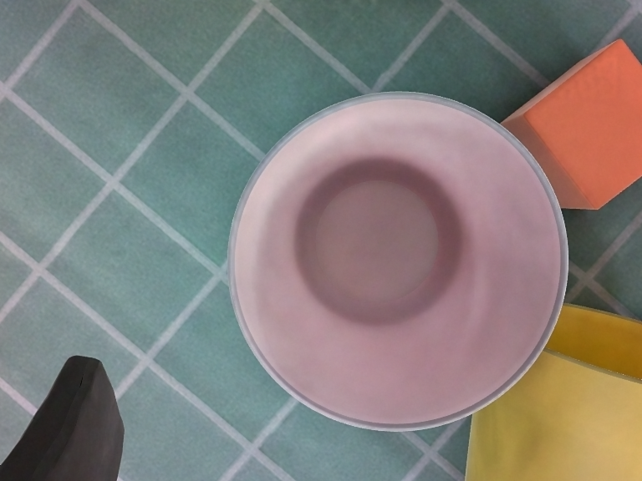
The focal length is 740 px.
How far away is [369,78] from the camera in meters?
0.25

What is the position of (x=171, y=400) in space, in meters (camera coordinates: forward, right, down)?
(0.254, -0.051, 0.055)

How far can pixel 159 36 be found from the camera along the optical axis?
0.25 metres

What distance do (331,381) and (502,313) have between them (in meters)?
0.05

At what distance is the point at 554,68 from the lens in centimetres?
24.3

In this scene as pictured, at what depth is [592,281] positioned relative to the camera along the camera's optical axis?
0.816 ft

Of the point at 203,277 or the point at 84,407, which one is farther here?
the point at 203,277

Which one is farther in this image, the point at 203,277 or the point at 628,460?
the point at 203,277

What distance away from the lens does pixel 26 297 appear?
253 mm

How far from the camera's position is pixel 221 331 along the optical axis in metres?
0.25

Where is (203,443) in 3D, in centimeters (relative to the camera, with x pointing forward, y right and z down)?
(25.5, -4.0, 7.0)

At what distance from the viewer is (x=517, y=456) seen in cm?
19.7

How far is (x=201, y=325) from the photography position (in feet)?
0.83

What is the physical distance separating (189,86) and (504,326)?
0.13 m

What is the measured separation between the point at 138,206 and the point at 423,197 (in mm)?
96

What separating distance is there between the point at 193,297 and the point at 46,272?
0.05m

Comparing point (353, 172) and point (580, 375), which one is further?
point (353, 172)
